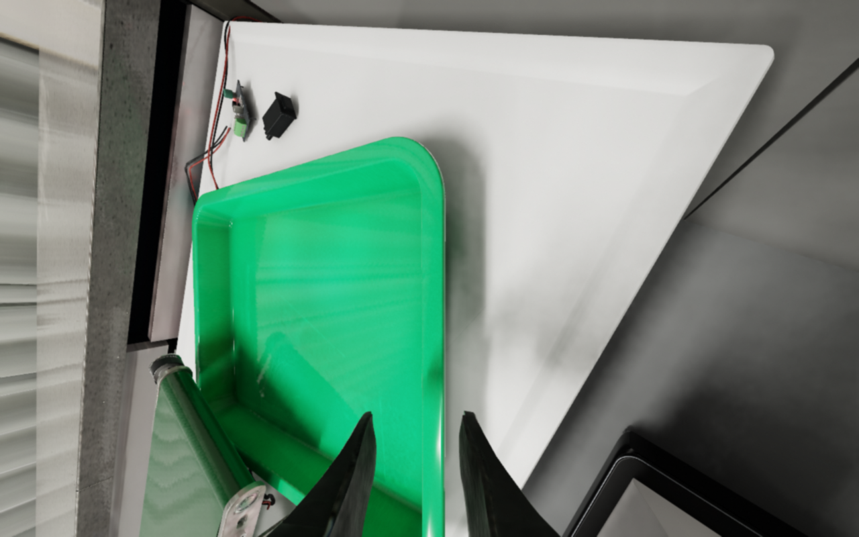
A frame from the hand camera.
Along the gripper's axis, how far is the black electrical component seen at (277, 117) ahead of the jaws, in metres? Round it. 0.19 metres
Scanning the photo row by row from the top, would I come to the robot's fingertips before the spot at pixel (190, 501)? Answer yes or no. yes
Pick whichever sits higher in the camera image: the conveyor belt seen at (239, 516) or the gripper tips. the gripper tips
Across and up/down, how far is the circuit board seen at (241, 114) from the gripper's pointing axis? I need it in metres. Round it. left 0.19 metres and up 0.16 metres
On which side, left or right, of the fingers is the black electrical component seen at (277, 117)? left
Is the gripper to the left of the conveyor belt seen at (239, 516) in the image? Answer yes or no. no
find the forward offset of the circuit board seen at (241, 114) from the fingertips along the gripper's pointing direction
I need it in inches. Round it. 10 inches
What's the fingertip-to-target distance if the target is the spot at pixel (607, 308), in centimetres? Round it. 10 centimetres
